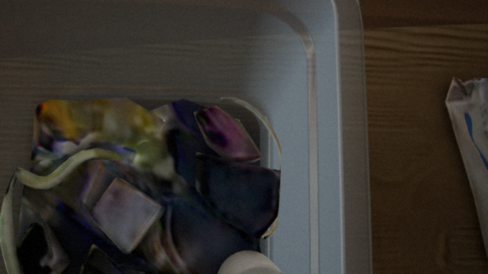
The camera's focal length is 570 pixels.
How far should the jaws open to grab the pale square-faced block @ <126, 210>?
Options: 4.1 cm | 8.6 cm | 5.9 cm | 12.6 cm
Answer: 4.1 cm
Estimate how far the dark navy container @ <259, 189> lies from the purple packet @ <228, 141> in the physical scene.
Options: 3.8 cm | 2.4 cm | 6.1 cm | 1.5 cm
Answer: 3.8 cm
